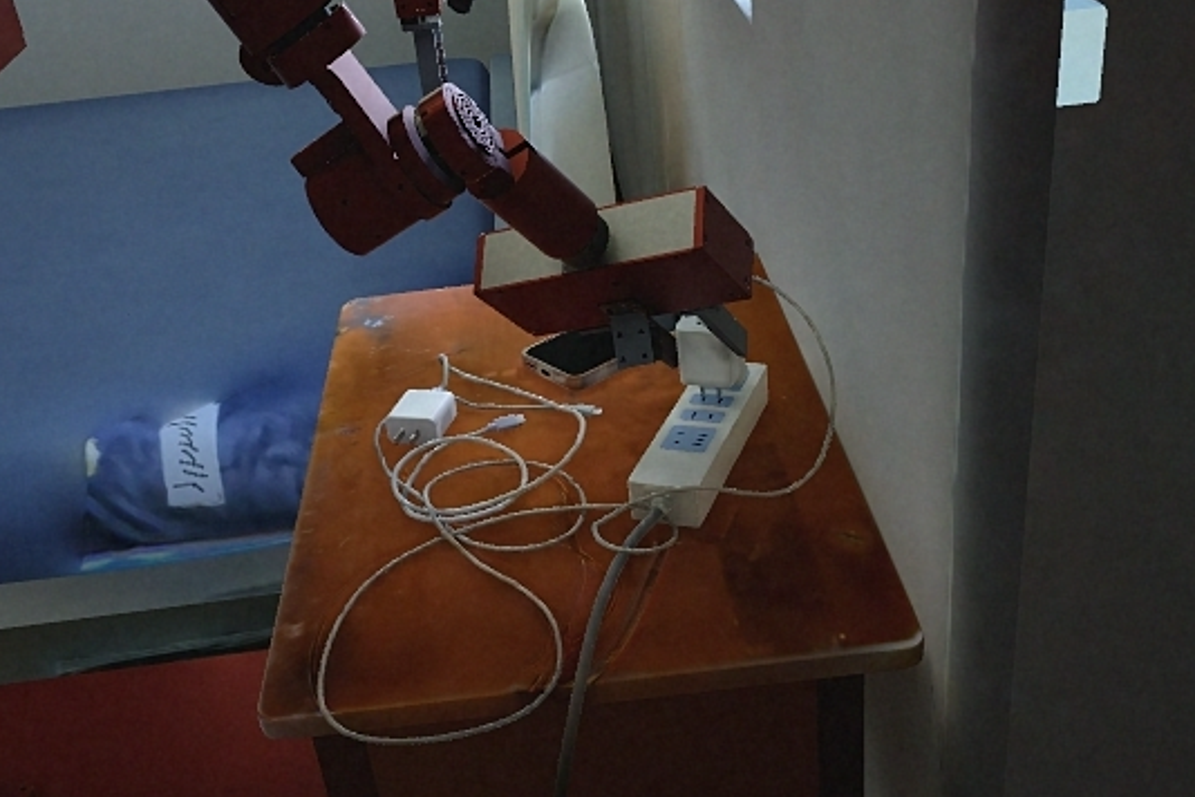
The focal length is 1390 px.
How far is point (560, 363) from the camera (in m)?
1.14
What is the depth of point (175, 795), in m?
1.48
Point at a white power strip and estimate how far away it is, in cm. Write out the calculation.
Location: (679, 457)
Opposite edges: (669, 414), (737, 458)
Size in pixels = √((737 - 669)² + (458 - 414)²) = 81 px
Actual size ≈ 5.9 cm
Depth = focal length × actual size / size in pixels = 1390 × 5.9 / 81 = 101.2 cm
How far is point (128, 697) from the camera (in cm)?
162.0
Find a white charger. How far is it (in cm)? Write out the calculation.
Location: (428, 417)
Opposite edges: (387, 417), (454, 417)
Size in pixels = 454 - 387 = 67 px
Actual size ≈ 5.2 cm
Depth = focal length × actual size / size in pixels = 1390 × 5.2 / 67 = 107.9 cm
